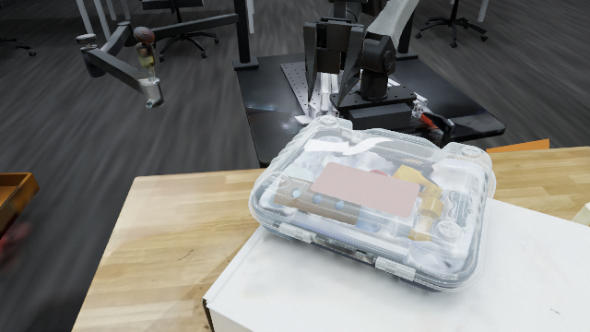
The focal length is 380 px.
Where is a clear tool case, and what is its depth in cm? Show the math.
Location: (383, 224)
Edge pixels: (258, 177), (487, 227)
Size in the image = sqrt((487 - 258)^2 + (227 - 177)^2) = 234 px
Physical size ≈ 27.5 cm
Distance = focal length * physical size / size in the image = 380 * 27.5 / 234 = 44.7 cm
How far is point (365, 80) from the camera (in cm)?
86.0
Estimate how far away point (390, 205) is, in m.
0.44
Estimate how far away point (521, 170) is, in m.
0.79
